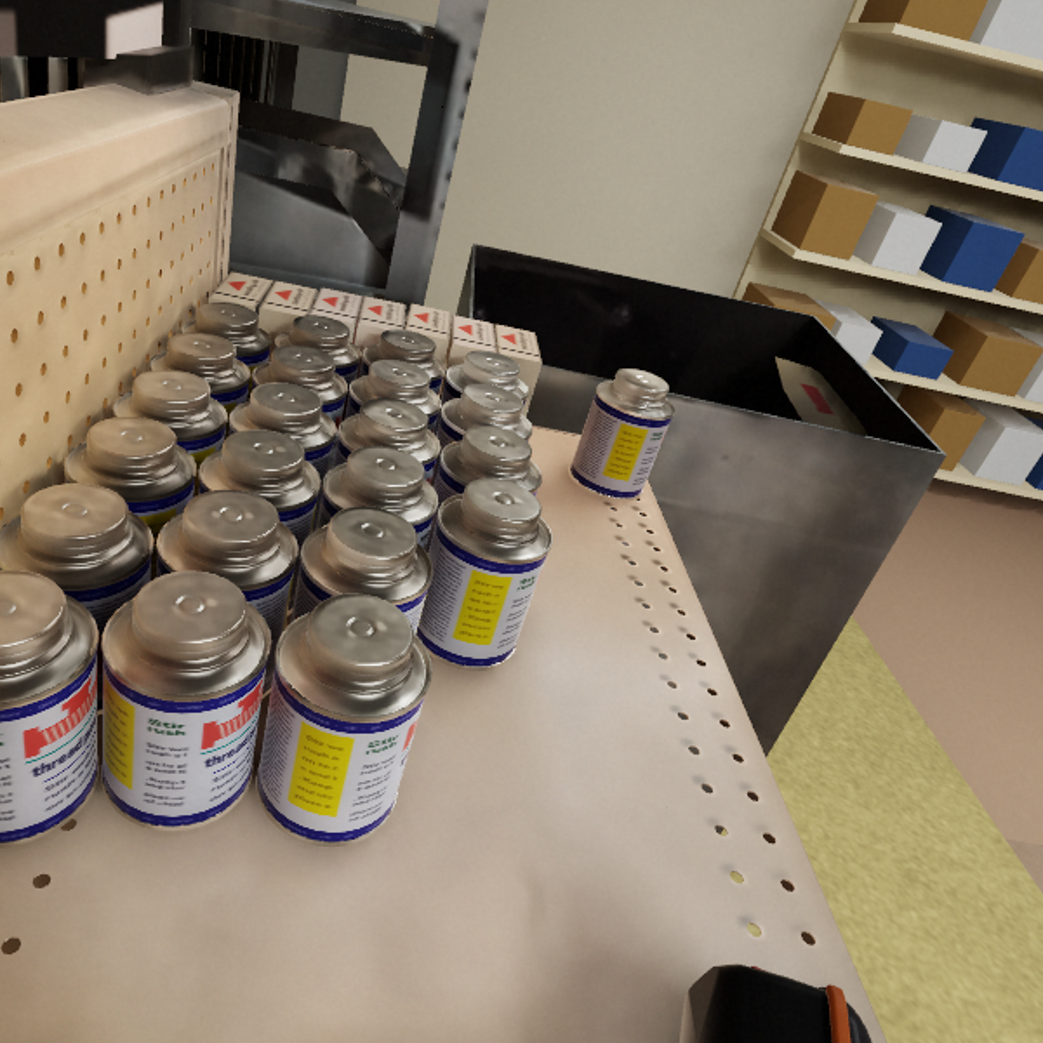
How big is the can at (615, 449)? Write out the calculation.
Real size ≈ 11.0 cm
Edges: (597, 495), (646, 372)
Size in pixels = √((646 − 597)² + (495 − 372)²) = 132 px
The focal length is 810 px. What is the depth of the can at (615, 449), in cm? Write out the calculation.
Distance = focal length × real size ÷ size in pixels = 810 × 11.0 ÷ 132 = 67.5 cm
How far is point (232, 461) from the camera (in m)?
0.423
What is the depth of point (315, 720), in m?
0.317
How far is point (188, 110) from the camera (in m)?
0.546
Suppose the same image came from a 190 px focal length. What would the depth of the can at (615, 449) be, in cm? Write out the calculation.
Distance = focal length × real size ÷ size in pixels = 190 × 11.0 ÷ 132 = 15.8 cm
